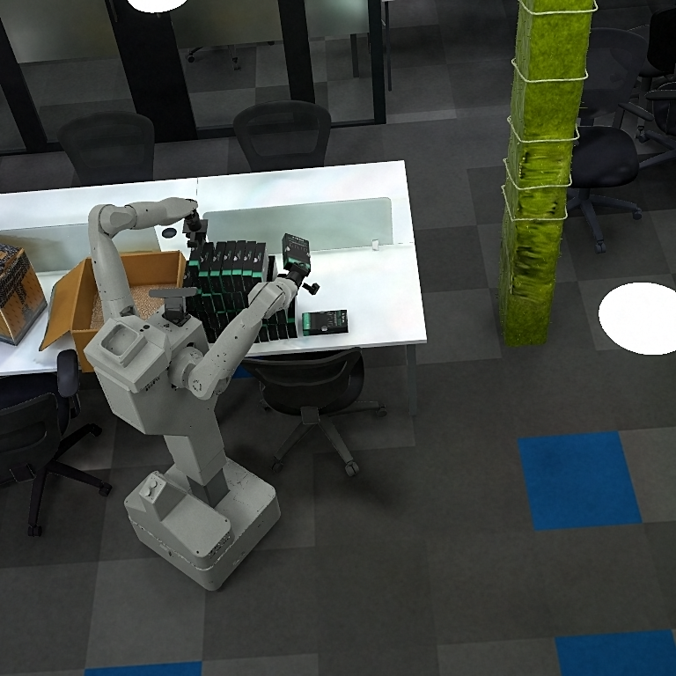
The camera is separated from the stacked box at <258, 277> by 4.01 m.
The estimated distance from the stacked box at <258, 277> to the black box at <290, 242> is 0.19 m.
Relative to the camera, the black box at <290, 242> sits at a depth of 4.02 m.
